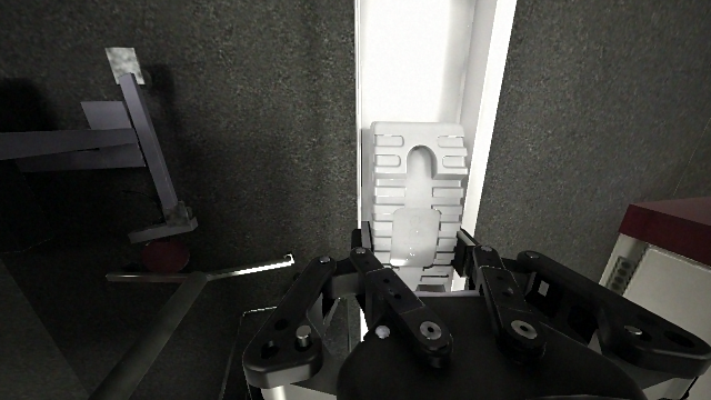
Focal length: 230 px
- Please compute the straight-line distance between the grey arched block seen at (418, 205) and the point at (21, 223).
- ~107.7 centimetres
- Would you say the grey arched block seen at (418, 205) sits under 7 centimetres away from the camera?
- No.
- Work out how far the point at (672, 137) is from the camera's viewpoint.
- Estimated at 108.9 centimetres.
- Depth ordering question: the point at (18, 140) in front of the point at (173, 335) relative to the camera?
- Yes.
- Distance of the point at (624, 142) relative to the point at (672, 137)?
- My estimate is 27.7 centimetres.
